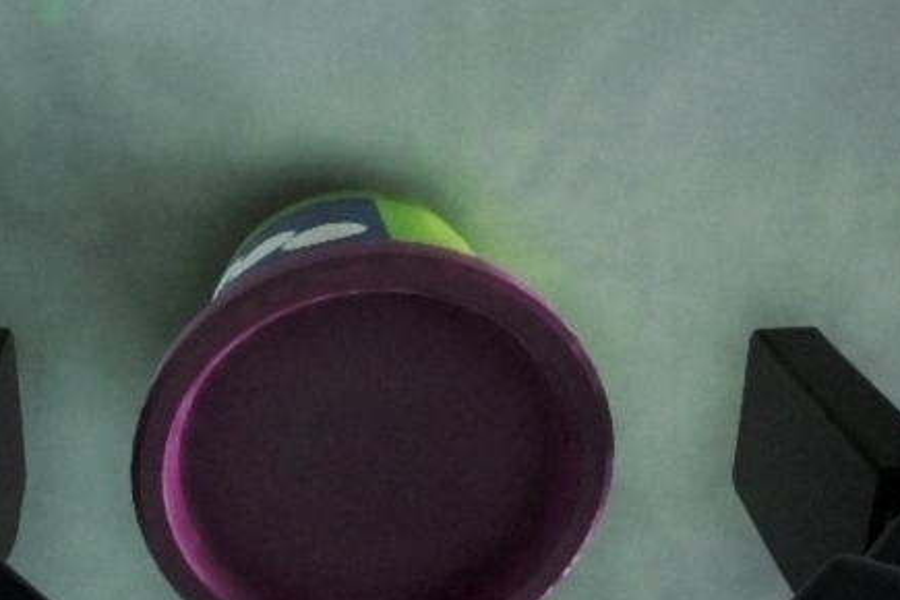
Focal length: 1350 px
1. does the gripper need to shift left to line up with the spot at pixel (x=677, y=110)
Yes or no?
No.
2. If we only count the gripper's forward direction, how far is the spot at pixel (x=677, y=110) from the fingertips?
0.9 in.
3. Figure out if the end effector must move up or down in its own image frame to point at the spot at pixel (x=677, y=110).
Up.
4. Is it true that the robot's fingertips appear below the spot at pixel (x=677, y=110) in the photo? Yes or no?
Yes.
